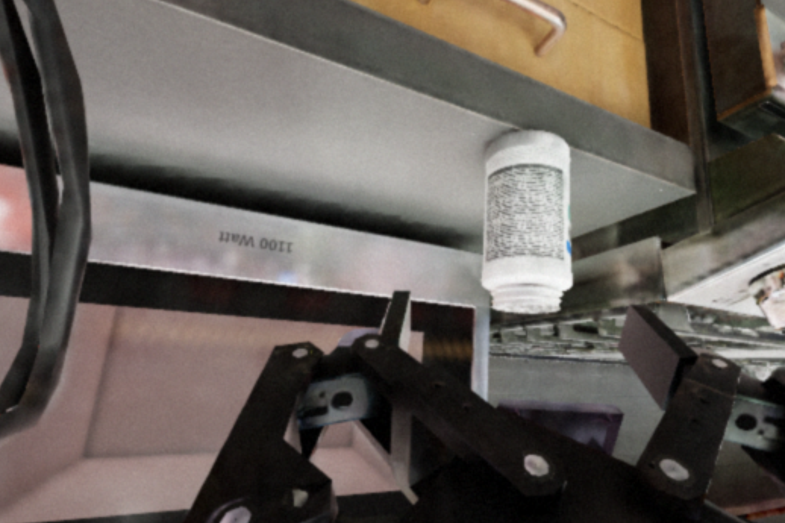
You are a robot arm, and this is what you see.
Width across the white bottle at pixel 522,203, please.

1.9 in

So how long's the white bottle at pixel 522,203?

4.2 in

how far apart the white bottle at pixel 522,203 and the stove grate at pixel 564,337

10.1 in

